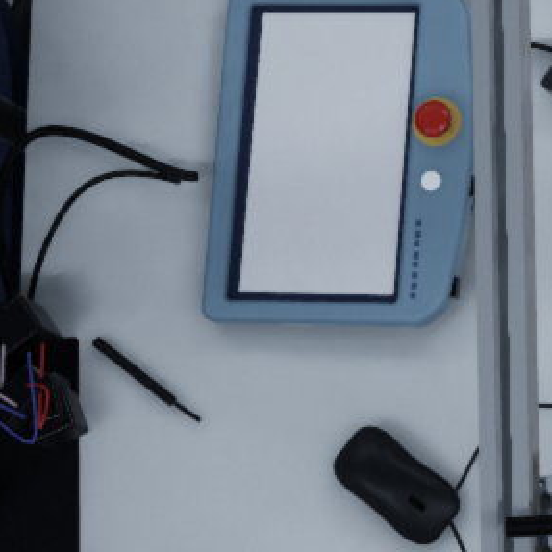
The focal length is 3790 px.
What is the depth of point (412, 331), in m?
3.241
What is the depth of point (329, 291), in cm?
323.8
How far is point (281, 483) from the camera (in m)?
3.238
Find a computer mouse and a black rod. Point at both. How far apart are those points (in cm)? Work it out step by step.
Computer mouse: pixel (381, 477), depth ≈ 318.2 cm
Black rod: pixel (166, 397), depth ≈ 326.8 cm
Gap across the image ≈ 19.9 cm
Depth gap = 326.8 - 318.2 = 8.6 cm
Straight-line distance = √(gap across the image² + depth gap²) = √(19.9² + 8.6²) = 21.7 cm
